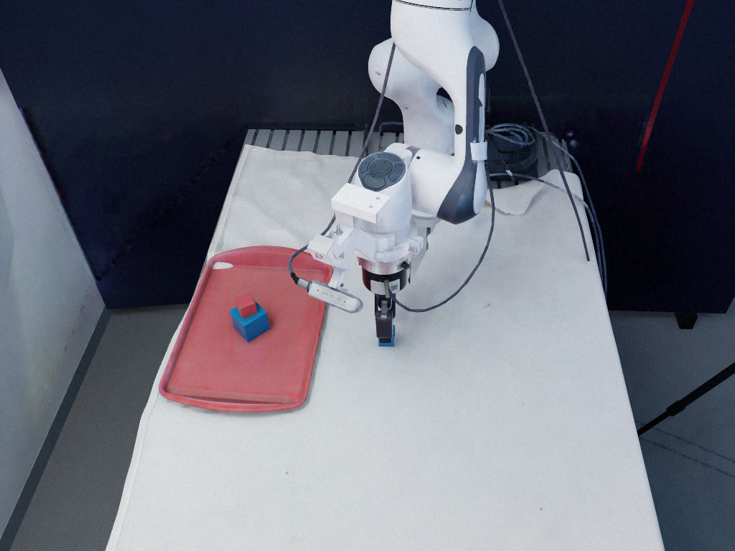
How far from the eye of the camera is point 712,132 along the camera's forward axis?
5.562ft

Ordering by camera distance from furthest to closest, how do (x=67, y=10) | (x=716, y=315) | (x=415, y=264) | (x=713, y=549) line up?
(x=716, y=315), (x=713, y=549), (x=67, y=10), (x=415, y=264)

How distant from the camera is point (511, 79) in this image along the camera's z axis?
1.63 m

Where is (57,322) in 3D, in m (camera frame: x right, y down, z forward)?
(-0.902, 0.137, 1.983)

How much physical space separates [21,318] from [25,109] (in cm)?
54.0

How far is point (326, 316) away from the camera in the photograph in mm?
1297

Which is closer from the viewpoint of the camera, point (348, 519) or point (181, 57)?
point (348, 519)

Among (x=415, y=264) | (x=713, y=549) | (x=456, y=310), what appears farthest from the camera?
(x=713, y=549)

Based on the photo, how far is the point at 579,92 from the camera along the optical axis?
1.64 m

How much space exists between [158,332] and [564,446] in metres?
1.55

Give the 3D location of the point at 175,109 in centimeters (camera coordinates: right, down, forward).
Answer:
(-49.2, -42.6, 174.5)

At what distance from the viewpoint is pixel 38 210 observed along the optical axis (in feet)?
6.12

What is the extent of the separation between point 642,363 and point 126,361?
1.63 meters

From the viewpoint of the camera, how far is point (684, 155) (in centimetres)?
174.9

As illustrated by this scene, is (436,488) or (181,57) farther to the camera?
(181,57)

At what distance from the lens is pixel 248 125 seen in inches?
69.79

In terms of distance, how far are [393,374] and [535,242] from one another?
0.45 meters

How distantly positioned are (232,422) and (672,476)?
1306 mm

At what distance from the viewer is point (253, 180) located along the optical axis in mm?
1597

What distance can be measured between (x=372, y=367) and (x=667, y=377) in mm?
1258

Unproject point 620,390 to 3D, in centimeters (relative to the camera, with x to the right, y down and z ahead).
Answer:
(43.1, 19.6, 115.9)

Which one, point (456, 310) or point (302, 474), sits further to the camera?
point (456, 310)

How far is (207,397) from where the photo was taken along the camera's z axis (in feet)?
3.85
